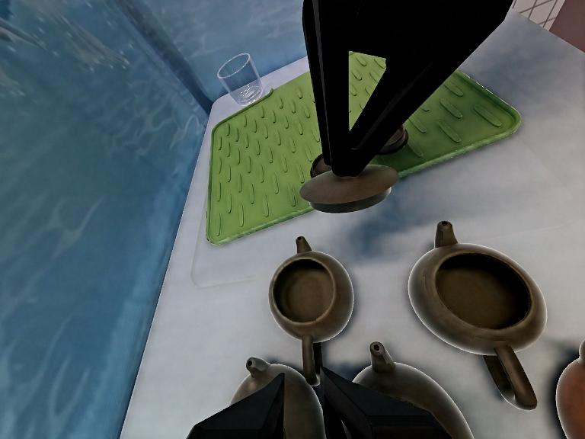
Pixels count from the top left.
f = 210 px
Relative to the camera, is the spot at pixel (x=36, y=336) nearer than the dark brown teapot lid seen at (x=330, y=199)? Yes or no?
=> No.
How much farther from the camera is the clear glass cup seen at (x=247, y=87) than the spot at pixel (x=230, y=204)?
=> Around 9.5cm.
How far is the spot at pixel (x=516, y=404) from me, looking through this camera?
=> Around 11.5cm.
